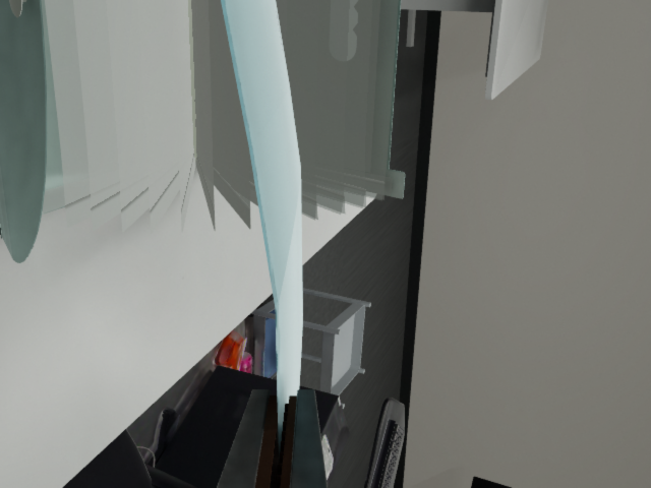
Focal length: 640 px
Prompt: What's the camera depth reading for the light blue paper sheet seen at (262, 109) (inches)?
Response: 6.0in

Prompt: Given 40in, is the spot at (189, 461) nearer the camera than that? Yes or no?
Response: no

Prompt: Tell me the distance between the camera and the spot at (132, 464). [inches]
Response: 44.2in

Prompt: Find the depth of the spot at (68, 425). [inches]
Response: 23.3in

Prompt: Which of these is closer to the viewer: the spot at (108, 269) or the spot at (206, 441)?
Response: the spot at (108, 269)

